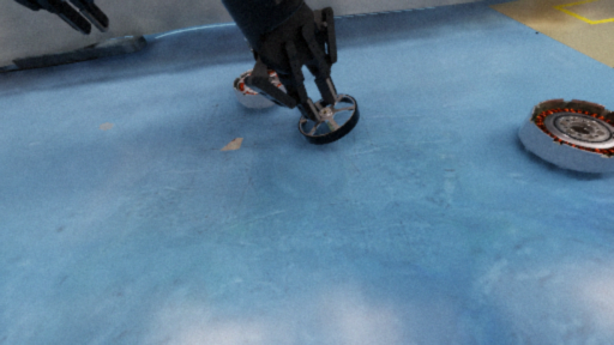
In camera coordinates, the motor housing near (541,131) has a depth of 25 cm.
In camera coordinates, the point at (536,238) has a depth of 21 cm.
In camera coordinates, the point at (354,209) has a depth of 25 cm.
